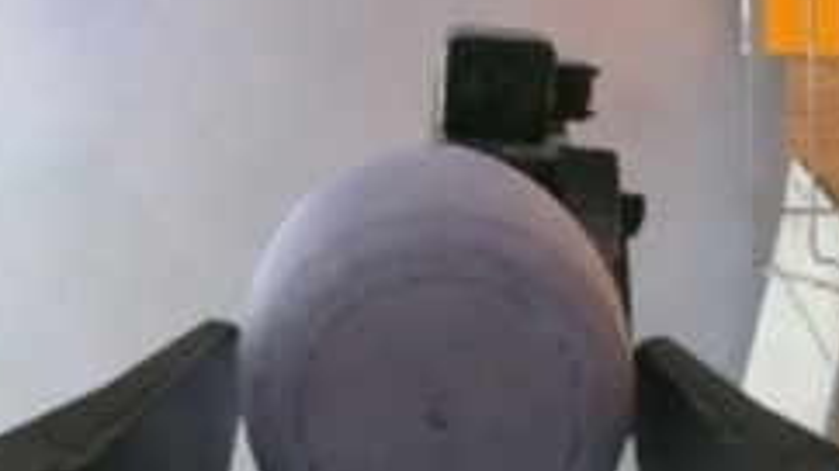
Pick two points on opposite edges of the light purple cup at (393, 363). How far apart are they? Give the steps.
Real size: about 5.3 cm
Edge pixels: (239, 363), (630, 363)
Size in the image = 630 - 239 = 391 px
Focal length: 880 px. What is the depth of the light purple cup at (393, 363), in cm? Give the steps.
Depth = focal length * real size / size in the image = 880 * 5.3 / 391 = 11.9 cm
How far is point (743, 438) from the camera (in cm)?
9.8
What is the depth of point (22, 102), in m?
0.74
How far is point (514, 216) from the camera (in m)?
0.12
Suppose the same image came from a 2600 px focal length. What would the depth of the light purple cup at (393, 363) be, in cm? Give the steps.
Depth = focal length * real size / size in the image = 2600 * 5.3 / 391 = 35.2 cm
